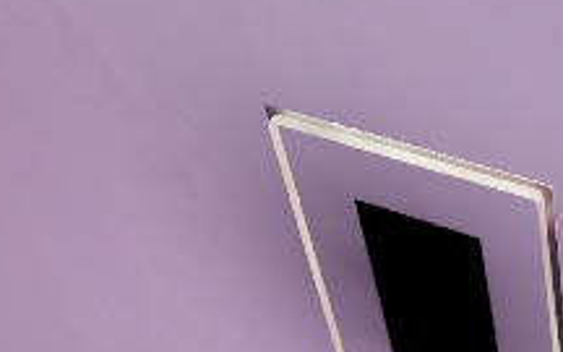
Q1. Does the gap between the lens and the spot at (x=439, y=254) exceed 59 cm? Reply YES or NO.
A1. NO

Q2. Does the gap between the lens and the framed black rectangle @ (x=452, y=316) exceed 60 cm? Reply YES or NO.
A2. NO

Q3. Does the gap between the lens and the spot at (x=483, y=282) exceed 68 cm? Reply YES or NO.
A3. NO

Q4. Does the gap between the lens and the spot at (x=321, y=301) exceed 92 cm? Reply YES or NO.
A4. NO

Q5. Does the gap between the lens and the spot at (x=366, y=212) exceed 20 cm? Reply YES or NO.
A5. YES

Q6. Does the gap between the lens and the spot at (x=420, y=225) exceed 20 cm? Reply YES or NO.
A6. YES

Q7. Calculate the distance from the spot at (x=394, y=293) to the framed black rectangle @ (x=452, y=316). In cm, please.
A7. 1.8

